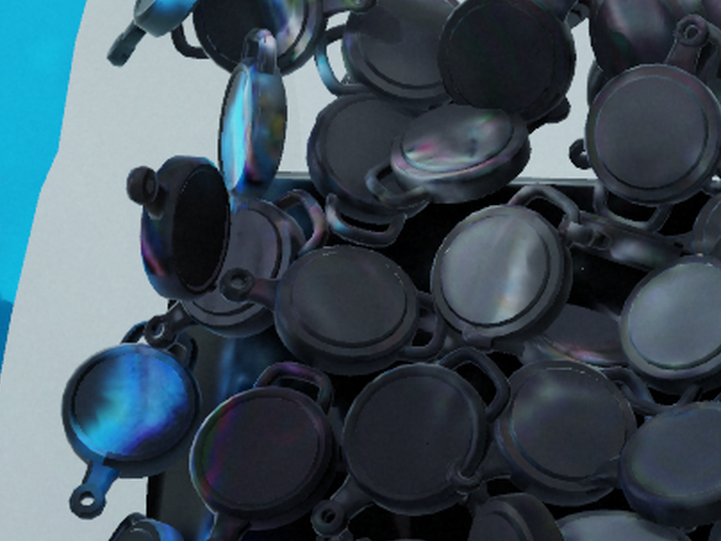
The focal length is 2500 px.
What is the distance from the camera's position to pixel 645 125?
0.455 meters

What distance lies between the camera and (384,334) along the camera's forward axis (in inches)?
17.40

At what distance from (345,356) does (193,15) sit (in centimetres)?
7.8

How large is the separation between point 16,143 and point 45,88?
12 mm

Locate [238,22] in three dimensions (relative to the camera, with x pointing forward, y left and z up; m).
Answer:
(0.470, 0.023, 0.047)

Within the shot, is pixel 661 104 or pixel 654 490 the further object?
pixel 661 104

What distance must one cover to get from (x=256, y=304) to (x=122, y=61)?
5.8cm

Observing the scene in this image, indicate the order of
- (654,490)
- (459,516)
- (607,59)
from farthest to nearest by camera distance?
(607,59)
(459,516)
(654,490)

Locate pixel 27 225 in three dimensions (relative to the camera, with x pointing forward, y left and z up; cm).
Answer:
(41.5, 5.5, 0.7)

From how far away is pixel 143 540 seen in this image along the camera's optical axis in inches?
18.13

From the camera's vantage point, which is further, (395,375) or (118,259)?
(118,259)

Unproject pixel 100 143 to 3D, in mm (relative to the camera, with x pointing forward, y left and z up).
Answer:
(492, 51, 25)

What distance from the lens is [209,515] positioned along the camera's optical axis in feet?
1.488

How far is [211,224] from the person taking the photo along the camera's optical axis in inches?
17.82

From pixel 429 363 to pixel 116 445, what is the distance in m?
0.060

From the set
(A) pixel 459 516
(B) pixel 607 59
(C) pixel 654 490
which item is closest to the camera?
(C) pixel 654 490

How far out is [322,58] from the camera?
0.469 meters

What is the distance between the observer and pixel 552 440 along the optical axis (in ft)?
1.393

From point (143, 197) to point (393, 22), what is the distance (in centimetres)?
6.9

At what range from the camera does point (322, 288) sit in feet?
1.466

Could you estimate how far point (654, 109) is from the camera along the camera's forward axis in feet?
1.493

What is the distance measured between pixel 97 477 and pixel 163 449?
0.043 feet
